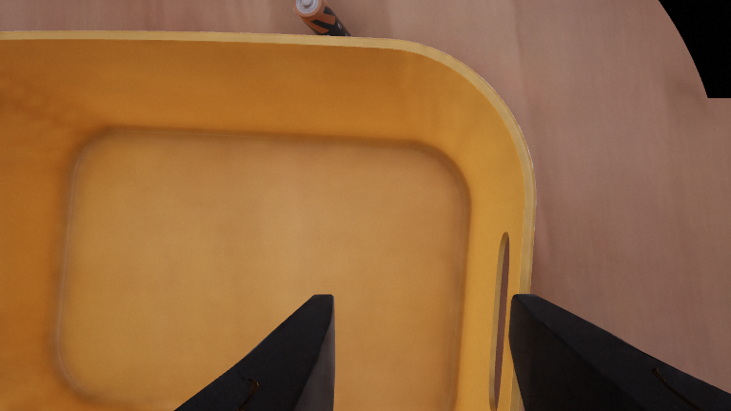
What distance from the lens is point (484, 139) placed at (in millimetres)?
173

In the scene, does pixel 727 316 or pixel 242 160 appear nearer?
pixel 727 316

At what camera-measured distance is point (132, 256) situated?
10.01 inches

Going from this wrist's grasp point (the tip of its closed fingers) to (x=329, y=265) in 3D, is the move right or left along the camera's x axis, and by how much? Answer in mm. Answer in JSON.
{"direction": "left", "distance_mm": 26}

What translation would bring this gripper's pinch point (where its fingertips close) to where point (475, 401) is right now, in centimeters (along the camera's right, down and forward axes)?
(2.1, 3.6, 6.5)

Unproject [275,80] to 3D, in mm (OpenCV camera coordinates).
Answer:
(-27, -38, 187)

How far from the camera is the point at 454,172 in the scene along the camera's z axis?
22.7cm

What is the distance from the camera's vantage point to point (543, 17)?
0.23m

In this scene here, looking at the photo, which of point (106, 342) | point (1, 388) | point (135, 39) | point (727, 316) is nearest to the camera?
point (135, 39)

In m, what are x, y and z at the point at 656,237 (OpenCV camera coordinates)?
(0.101, 0.011, 0.215)

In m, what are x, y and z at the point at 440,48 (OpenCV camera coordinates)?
(0.028, -0.060, 0.234)

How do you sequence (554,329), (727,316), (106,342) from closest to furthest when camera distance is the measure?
(554,329)
(727,316)
(106,342)

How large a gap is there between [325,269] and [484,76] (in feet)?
0.31

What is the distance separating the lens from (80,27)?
26.8cm

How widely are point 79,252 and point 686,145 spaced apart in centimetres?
24.0

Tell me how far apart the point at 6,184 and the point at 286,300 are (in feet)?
0.38

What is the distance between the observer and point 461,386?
214 millimetres

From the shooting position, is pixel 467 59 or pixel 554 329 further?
pixel 467 59

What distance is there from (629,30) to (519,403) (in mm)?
145

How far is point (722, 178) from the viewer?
0.692ft

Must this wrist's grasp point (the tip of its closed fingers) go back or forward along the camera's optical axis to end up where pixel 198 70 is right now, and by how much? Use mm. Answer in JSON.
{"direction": "forward", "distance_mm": 66}

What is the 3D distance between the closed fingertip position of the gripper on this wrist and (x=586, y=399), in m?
0.04

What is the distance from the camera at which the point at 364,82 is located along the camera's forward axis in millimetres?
180

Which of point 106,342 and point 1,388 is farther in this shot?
point 106,342

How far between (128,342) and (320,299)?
0.551 ft

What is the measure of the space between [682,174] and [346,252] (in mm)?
123

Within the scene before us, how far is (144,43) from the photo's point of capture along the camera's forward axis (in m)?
0.17
